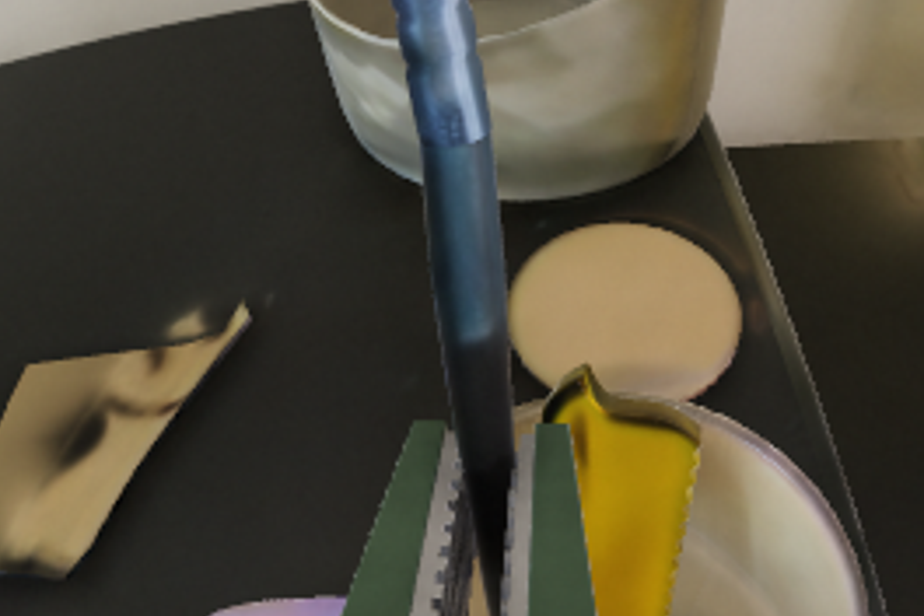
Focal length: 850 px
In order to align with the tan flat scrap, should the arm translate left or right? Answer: left
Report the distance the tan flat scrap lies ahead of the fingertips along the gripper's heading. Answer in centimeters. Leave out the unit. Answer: 12.9
